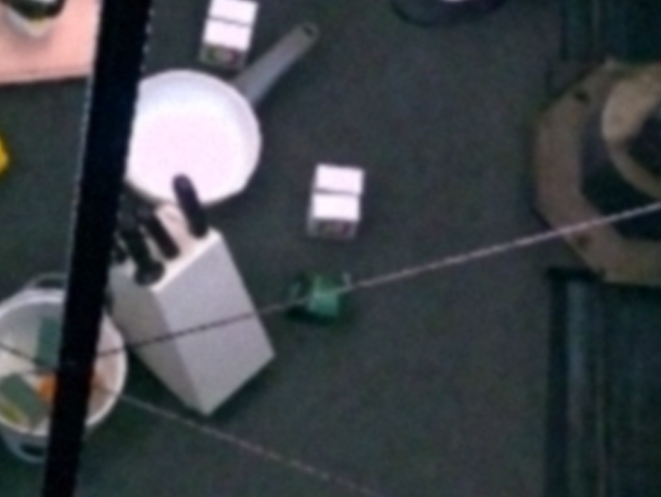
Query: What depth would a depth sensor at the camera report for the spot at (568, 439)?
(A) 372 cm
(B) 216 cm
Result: (B)
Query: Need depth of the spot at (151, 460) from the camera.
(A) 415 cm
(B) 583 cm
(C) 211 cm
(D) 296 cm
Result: (C)
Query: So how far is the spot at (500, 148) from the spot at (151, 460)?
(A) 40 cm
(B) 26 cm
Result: (A)
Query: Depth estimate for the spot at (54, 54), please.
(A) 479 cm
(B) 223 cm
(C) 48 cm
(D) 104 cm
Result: (B)
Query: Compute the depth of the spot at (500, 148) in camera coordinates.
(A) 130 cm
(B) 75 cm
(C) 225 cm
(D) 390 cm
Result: (C)
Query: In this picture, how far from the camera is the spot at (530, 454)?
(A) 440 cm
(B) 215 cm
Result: (B)
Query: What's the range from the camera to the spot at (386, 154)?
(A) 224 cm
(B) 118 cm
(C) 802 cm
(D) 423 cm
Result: (A)
